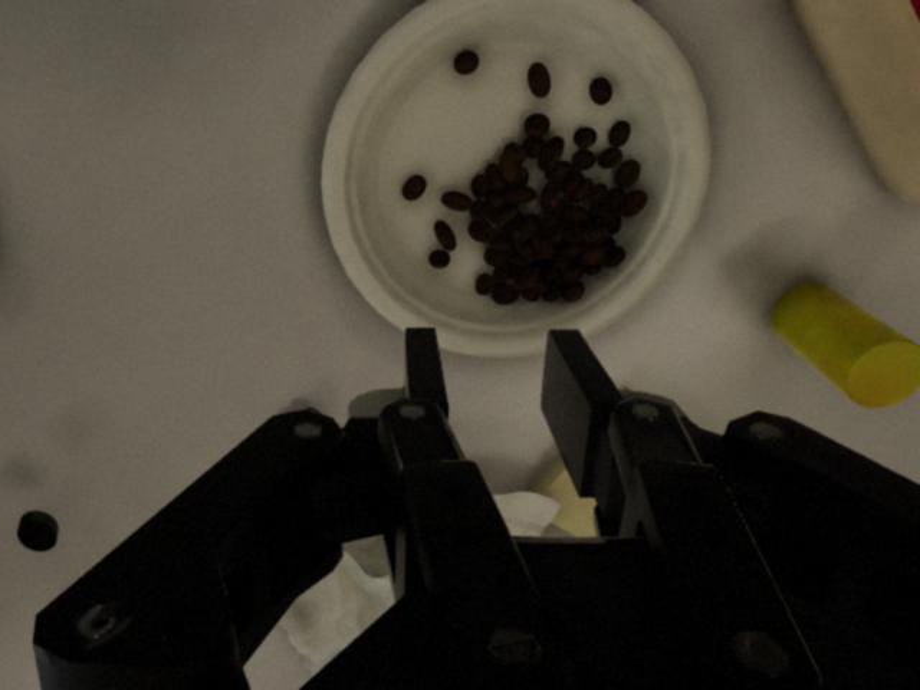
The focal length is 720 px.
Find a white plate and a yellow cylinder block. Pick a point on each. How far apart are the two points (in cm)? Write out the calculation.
White plate: pixel (380, 141), depth ≈ 28.9 cm
Yellow cylinder block: pixel (805, 325), depth ≈ 30.2 cm
Offset across the image ≈ 19.2 cm
Depth offset = 30.2 − 28.9 = 1.3 cm
Distance = √(offset across the image² + depth offset²) = √(19.2² + 1.3²) = 19.2 cm
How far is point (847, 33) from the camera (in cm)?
24.7
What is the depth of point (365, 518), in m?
0.126
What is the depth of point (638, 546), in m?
0.100
